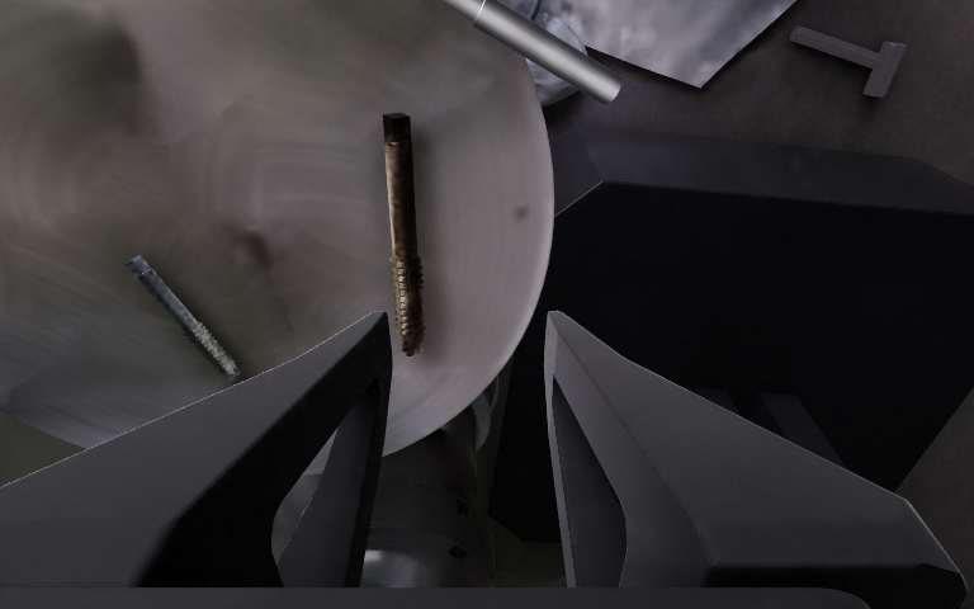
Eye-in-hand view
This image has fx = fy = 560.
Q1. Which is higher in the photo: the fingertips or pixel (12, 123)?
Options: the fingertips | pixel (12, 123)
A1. pixel (12, 123)

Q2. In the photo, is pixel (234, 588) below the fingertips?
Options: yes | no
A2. yes

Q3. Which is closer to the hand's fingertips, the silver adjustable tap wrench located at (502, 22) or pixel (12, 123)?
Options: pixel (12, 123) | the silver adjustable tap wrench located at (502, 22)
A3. the silver adjustable tap wrench located at (502, 22)

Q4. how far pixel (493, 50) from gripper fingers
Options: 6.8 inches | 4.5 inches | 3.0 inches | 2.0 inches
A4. 3.0 inches

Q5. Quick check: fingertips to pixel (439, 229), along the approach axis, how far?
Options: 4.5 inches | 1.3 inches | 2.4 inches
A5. 2.4 inches

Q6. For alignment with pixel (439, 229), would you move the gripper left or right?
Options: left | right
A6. left

